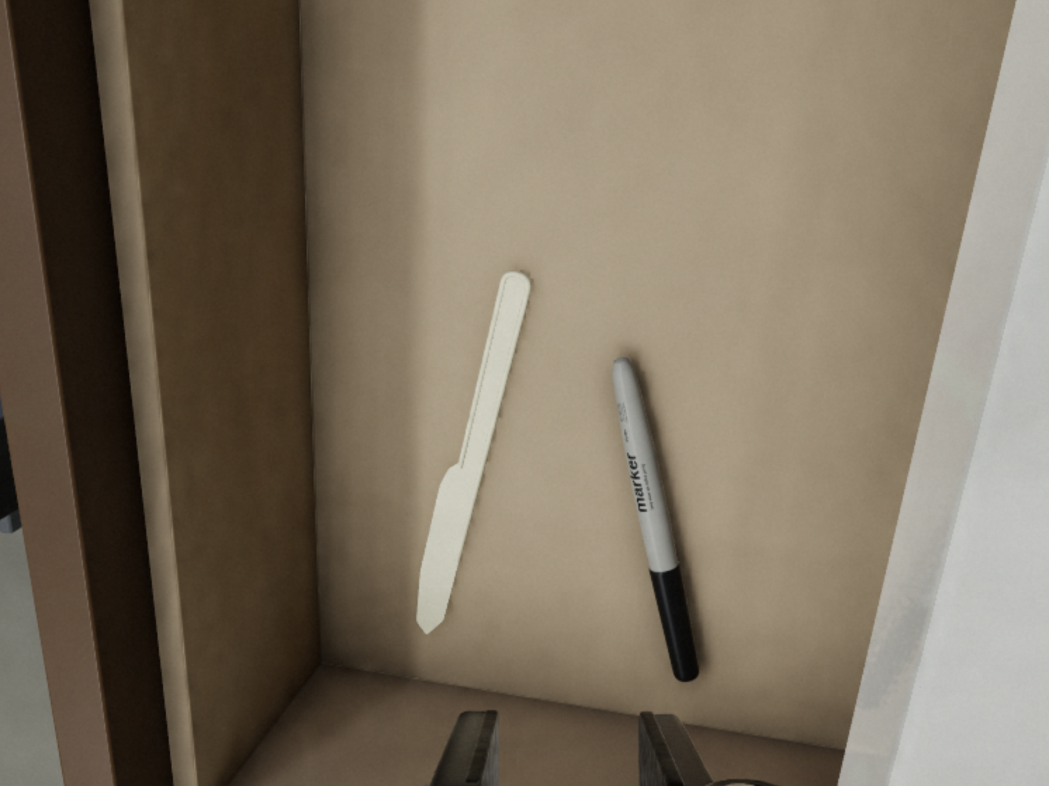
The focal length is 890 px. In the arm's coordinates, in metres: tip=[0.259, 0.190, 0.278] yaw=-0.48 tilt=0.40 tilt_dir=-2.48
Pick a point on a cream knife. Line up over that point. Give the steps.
Cream knife: pixel (480, 422)
Going straight down, the gripper lands at: (662, 399)
Offset right in the image ≈ -0.071 m
Offset up in the image ≈ -0.012 m
Image right, in the arm's axes = (cos(yaw), sin(yaw)) = (cos(-0.48), sin(-0.48)) = (0.887, -0.462)
Image up, in the arm's axes = (-sin(yaw), cos(yaw)) = (0.462, 0.887)
Move = offset right × image right + offset up × image up = -0.071 × (0.887, -0.462) + (-0.012) × (0.462, 0.887) = (-0.069, 0.022) m
Goal = tip + move = (0.259, 0.190) + (-0.069, 0.022) = (0.190, 0.212) m
Distance to move = √((-0.069)² + 0.022²) = 0.072 m
Lined up already (within 0.02 m)? 0.072 ≥ 0.02, so no
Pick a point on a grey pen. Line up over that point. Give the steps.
Grey pen: pixel (679, 654)
Going straight down, the gripper lands at: (662, 399)
Offset right in the image ≈ 0.012 m
Offset up in the image ≈ -0.103 m
Image right, in the arm's axes = (cos(yaw), sin(yaw)) = (cos(-0.48), sin(-0.48)) = (0.887, -0.462)
Image up, in the arm's axes = (-sin(yaw), cos(yaw)) = (0.462, 0.887)
Move = offset right × image right + offset up × image up = 0.012 × (0.887, -0.462) + (-0.103) × (0.462, 0.887) = (-0.037, -0.097) m
Goal = tip + move = (0.259, 0.190) + (-0.037, -0.097) = (0.222, 0.093) m
Distance to move = √((-0.037)² + (-0.097)²) = 0.104 m
Lined up already (within 0.02 m)? 0.104 ≥ 0.02, so no
